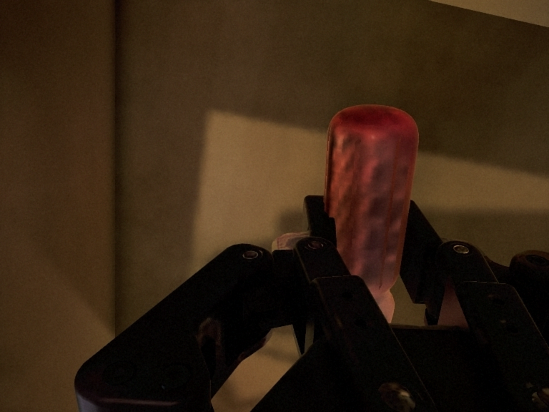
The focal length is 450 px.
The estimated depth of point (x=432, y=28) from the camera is 168 mm.
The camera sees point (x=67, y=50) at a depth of 135 mm.
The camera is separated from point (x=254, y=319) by 119 mm.
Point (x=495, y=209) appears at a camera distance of 209 mm.
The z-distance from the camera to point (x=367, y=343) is 81 mm.
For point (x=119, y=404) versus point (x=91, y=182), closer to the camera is point (x=119, y=404).
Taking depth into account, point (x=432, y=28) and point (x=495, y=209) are 91 mm apart.
